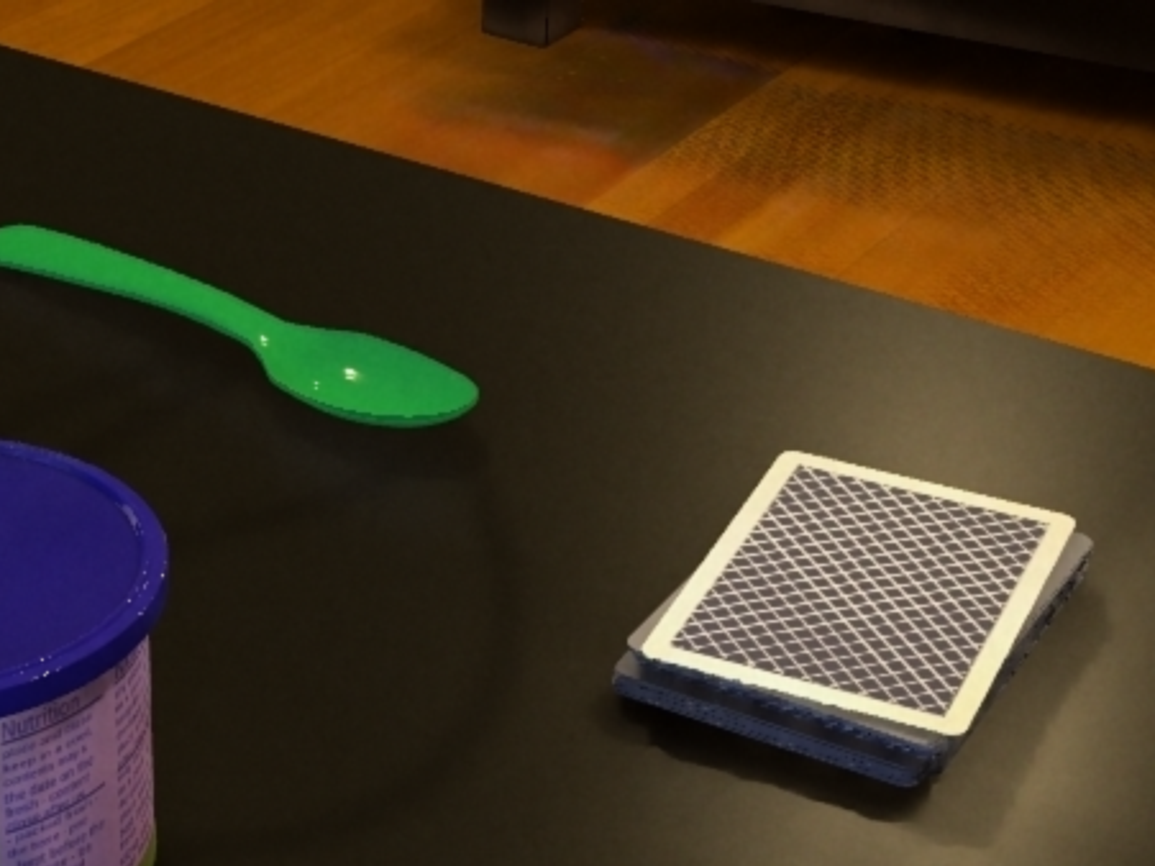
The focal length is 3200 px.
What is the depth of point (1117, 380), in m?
0.747
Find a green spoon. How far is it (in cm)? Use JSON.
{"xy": [357, 390], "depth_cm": 72.5}
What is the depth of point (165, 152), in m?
0.845
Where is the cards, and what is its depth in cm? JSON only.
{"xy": [856, 567], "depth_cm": 63.4}
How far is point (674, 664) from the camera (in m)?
0.602
